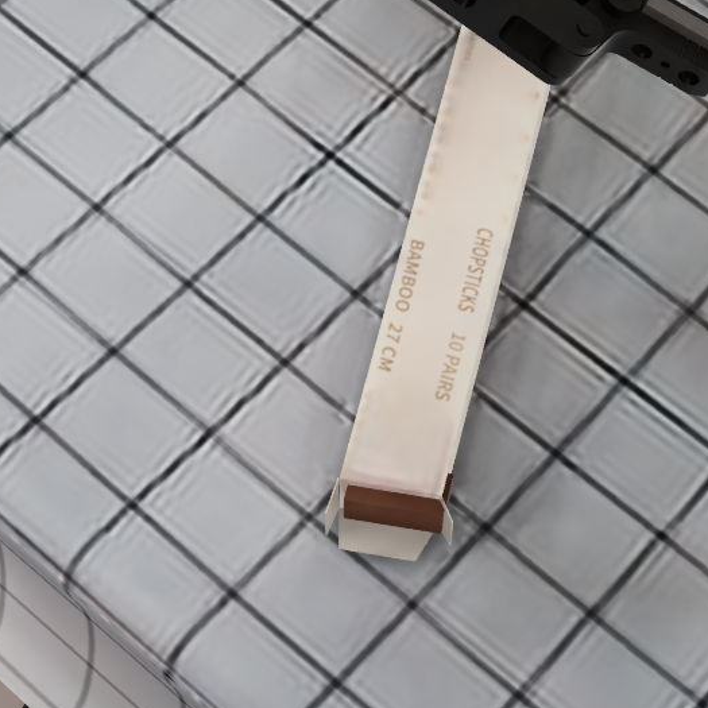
the spot at (x=395, y=26) distance from lens (mm): 803
depth at the long white cardboard box @ (x=405, y=476) (mm): 687
depth of the spot at (x=599, y=72) (mm): 794
the spot at (x=395, y=26) distance from the long white cardboard box @ (x=405, y=476) (mm): 206
shallower of the spot at (x=429, y=602) and the spot at (x=443, y=3): spot at (x=443, y=3)
